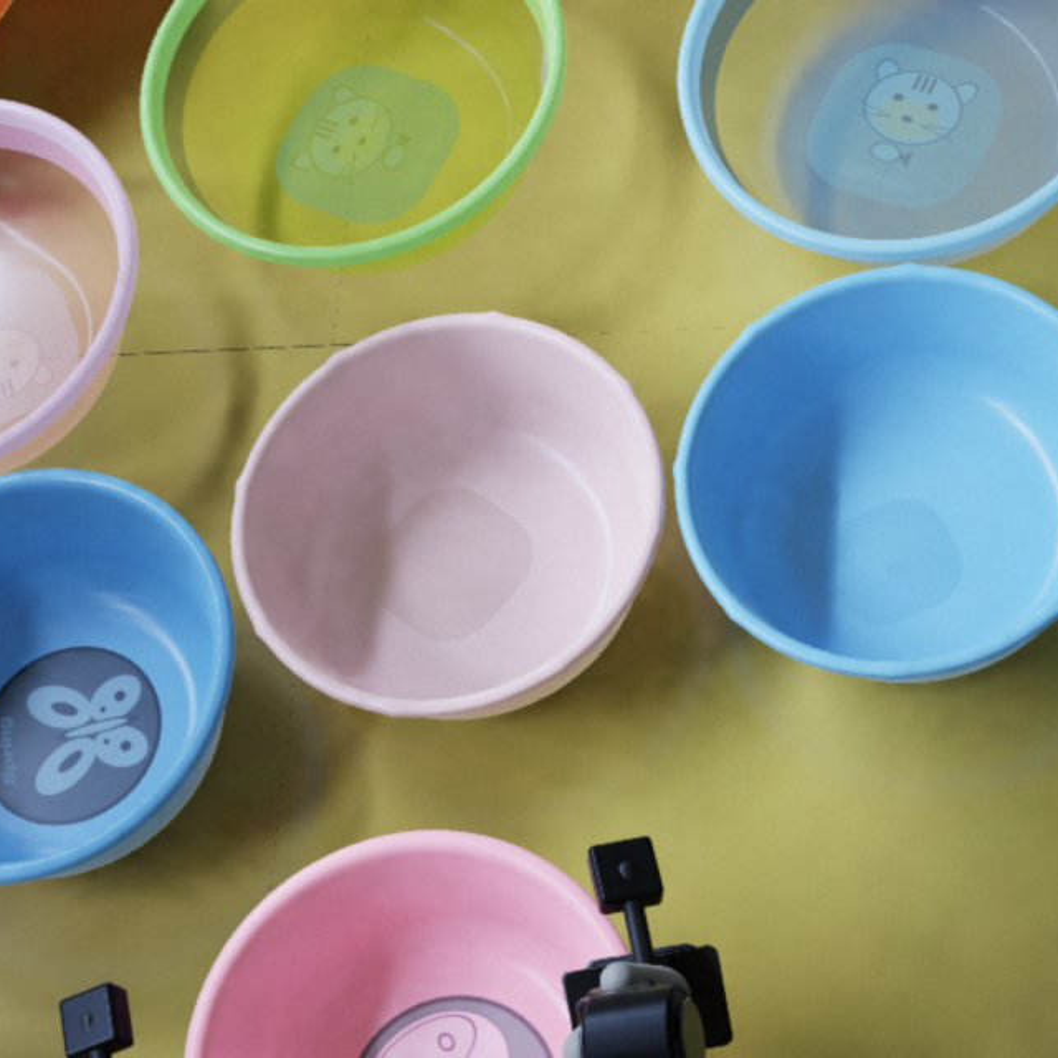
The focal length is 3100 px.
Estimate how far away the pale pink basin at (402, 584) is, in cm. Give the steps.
Physical size ≈ 34.8 cm
Opposite edges: (353, 705), (543, 324)
Apparent size = √((543 - 353)² + (705 - 324)²) = 426 px
Distance from the camera = focal length · physical size / apparent size = 3100 · 34.8 / 426 = 253.2 cm
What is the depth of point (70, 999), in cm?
203.7
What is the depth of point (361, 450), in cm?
256.1
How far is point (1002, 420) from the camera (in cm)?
248.0
